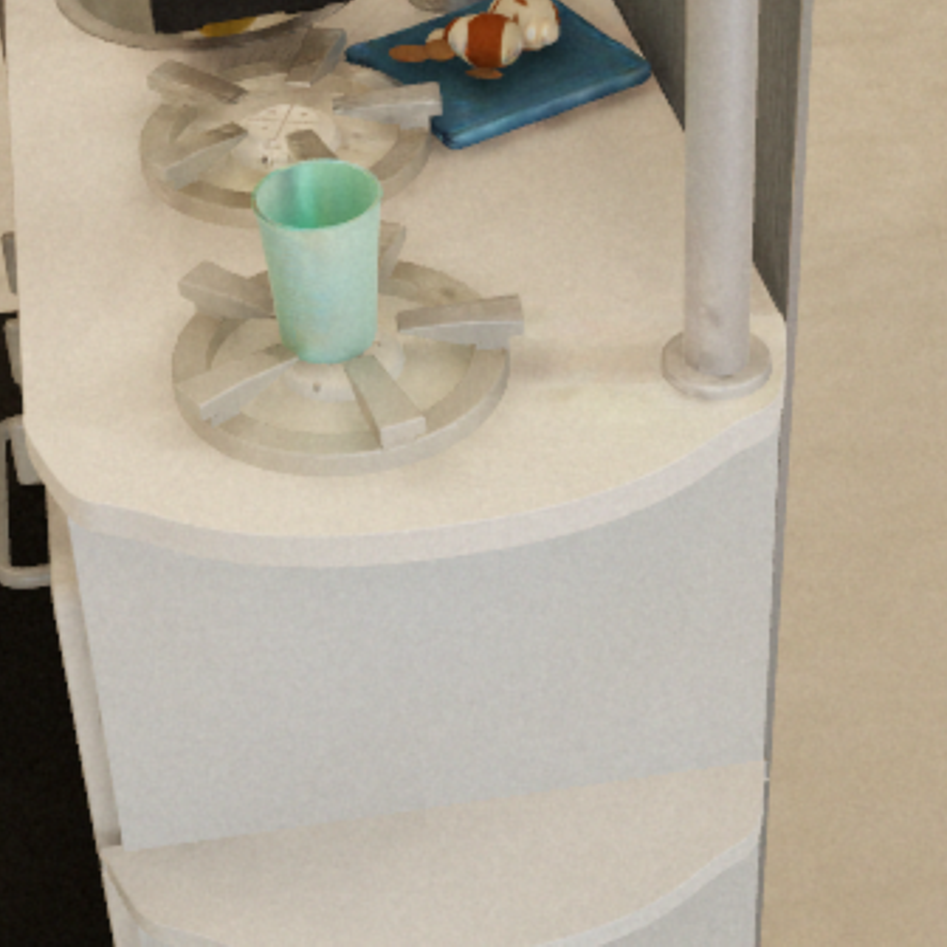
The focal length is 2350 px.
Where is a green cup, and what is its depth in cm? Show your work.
Pixel: (319, 317)
Endpoints: (317, 161), (317, 363)
Size in pixels = 363 - 161 = 202 px
Physical size ≈ 7.7 cm
Depth = focal length * physical size / size in pixels = 2350 * 7.7 / 202 = 89.6 cm
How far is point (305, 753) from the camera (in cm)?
101.0
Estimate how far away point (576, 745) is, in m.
1.02
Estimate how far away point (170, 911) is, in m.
1.00
